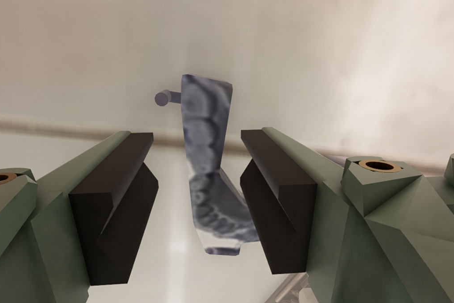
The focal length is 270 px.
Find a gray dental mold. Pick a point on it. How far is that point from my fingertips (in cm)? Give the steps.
Where the fingertips would meet: pixel (198, 160), depth: about 9.9 cm
Gray dental mold: pixel (226, 236), depth: about 11.2 cm
Ahead = object depth - fingertip depth = 11.2 - 9.9 = 1.3 cm
Right of the fingertips: about 1.0 cm
Down from the fingertips: about 3.1 cm
Distance = sqrt(ahead^2 + right^2 + down^2) = sqrt(1.3^2 + 1.0^2 + 3.1^2) = 3.5 cm
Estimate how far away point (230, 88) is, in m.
0.090
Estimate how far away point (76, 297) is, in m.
0.050
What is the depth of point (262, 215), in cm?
7.2
